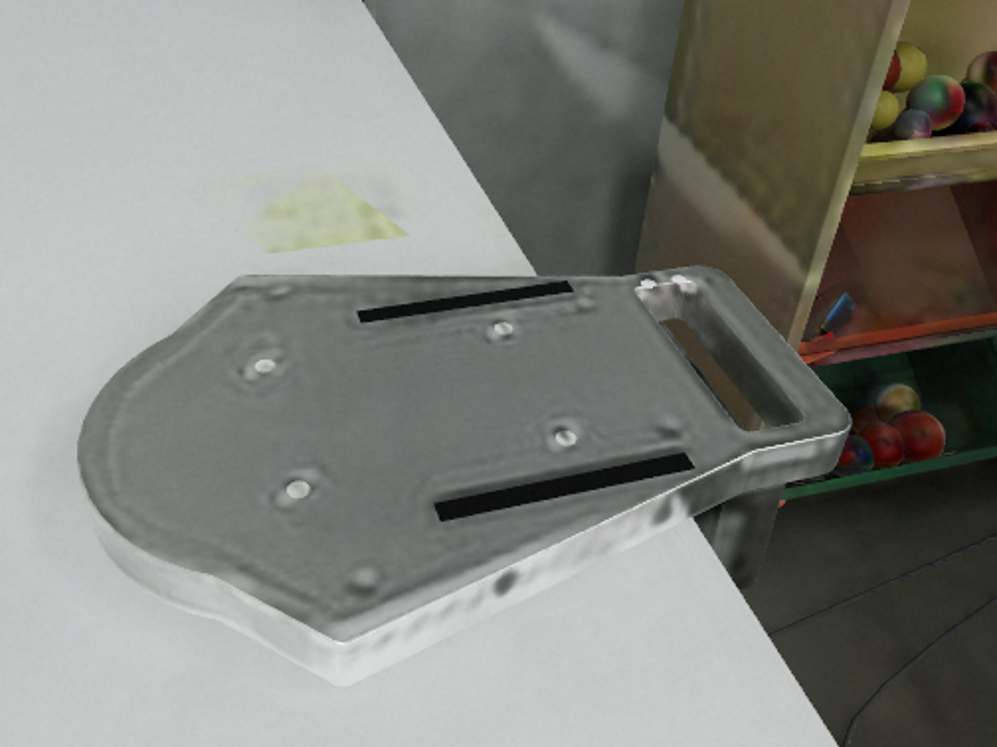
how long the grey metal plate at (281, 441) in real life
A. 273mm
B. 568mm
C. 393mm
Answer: A
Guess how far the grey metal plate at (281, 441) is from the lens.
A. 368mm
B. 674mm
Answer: A
